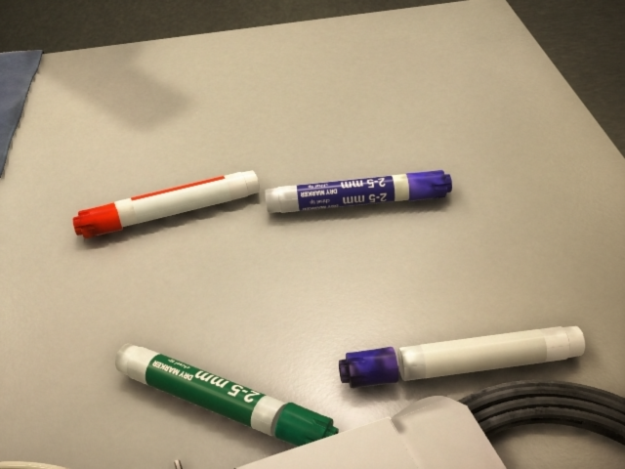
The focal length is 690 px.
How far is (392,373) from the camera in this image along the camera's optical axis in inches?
13.87

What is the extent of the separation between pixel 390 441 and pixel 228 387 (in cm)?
8.8

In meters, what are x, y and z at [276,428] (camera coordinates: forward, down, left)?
(0.334, 0.094, 0.017)

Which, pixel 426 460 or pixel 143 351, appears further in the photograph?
pixel 143 351

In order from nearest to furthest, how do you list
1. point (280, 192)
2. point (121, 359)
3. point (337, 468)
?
point (337, 468) → point (121, 359) → point (280, 192)

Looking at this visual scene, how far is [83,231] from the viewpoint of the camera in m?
0.441

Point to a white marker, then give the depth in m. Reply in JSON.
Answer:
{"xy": [437, 363], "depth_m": 0.353}

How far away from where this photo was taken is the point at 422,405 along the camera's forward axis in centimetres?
33.8

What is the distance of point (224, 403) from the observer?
0.343m

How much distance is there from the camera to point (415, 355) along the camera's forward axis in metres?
0.354

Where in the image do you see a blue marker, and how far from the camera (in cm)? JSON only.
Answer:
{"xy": [293, 201], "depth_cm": 44.8}

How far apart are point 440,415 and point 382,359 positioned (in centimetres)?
4.6

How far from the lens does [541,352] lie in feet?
1.168

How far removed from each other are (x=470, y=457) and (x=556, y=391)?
0.227ft

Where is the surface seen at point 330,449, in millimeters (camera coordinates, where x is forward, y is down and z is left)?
(305, 95, -8)

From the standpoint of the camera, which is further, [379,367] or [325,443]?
[379,367]

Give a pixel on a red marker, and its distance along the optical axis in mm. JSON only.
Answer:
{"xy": [147, 206], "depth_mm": 449}

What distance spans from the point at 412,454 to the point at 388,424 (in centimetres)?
1.8

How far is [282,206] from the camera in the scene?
44.9 cm

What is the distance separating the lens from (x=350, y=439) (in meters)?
0.308

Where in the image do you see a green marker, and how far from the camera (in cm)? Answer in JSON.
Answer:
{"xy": [182, 387], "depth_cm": 35.2}
